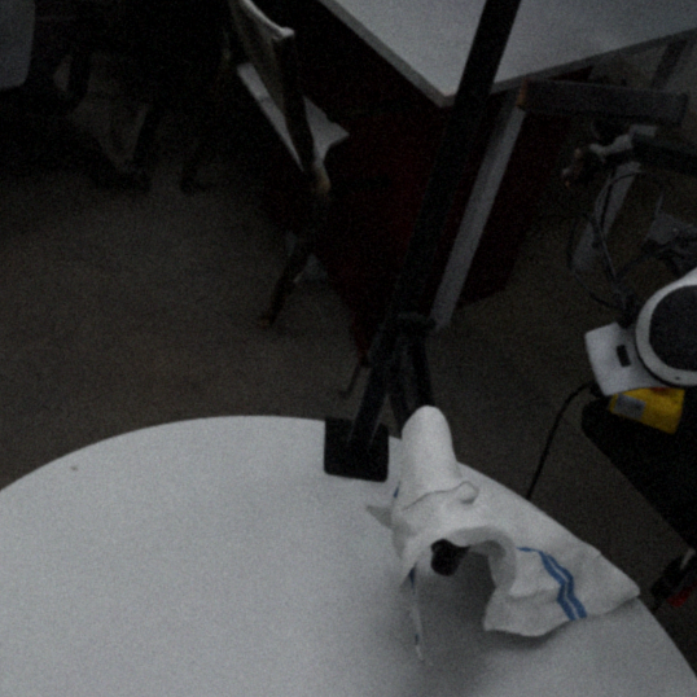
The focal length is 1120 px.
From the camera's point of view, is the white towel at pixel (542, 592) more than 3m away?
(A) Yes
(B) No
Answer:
(B)
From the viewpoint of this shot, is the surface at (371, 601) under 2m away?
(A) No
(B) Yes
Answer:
(B)
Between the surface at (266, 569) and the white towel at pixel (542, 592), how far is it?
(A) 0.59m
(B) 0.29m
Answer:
(B)
